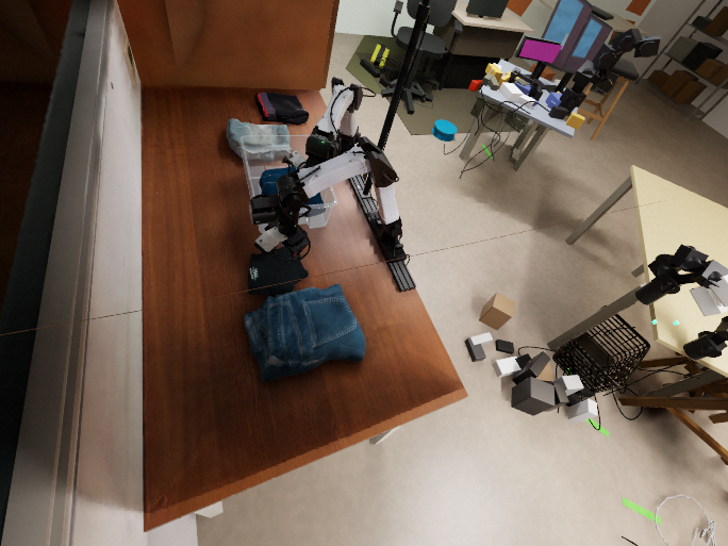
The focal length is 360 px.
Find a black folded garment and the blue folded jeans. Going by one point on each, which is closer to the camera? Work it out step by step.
Black folded garment: at (288, 108), depth ≈ 168.0 cm
Blue folded jeans: at (277, 342), depth ≈ 94.8 cm
Depths: 94.8 < 168.0
Closer: blue folded jeans
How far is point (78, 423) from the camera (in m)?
0.504
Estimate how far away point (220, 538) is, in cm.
125.7
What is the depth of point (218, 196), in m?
1.280
